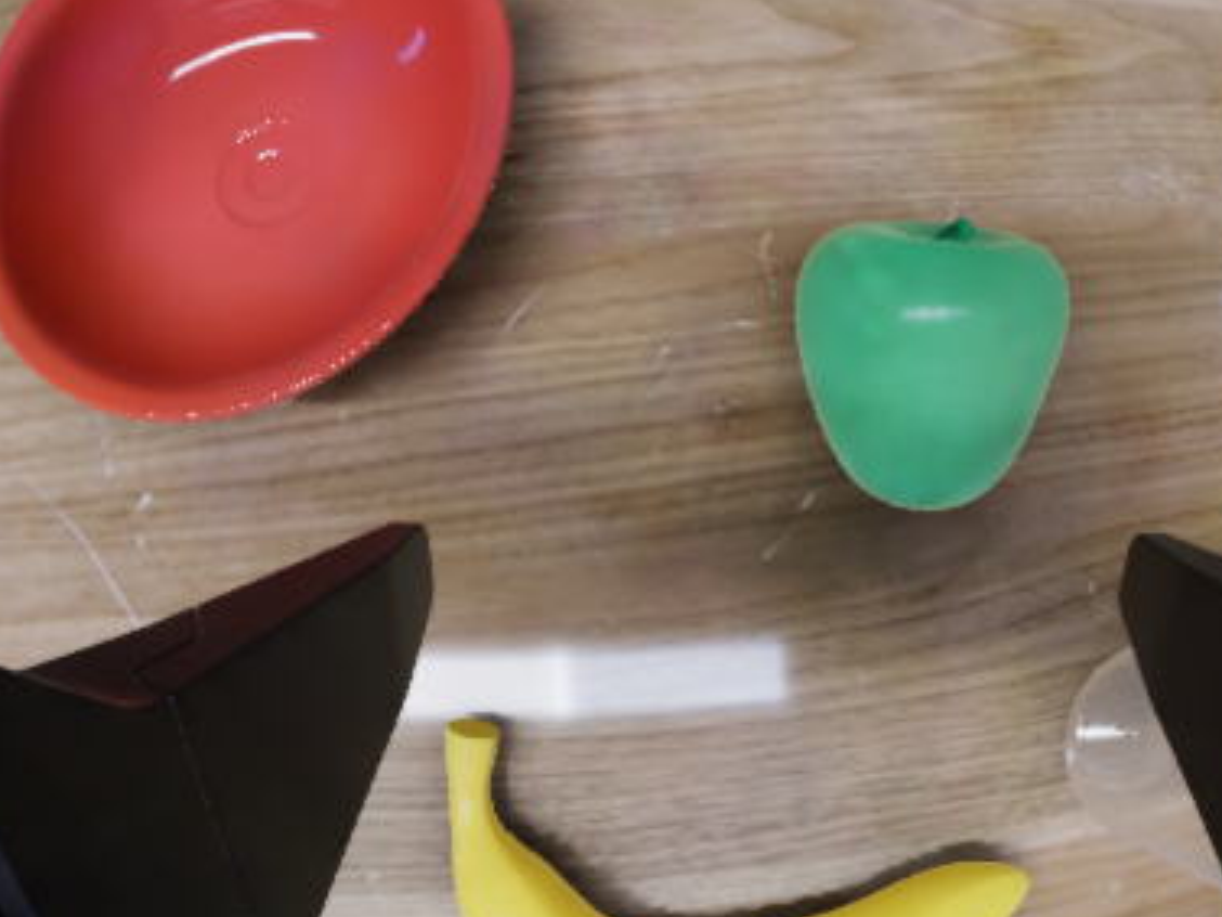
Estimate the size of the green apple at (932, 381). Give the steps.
Physical size ~ 7.6 cm
Edges: (932, 221), (932, 510)
Size in pixels = 510 - 221 = 289 px
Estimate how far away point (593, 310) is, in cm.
26.7
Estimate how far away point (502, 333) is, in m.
0.264
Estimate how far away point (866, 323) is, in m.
0.209
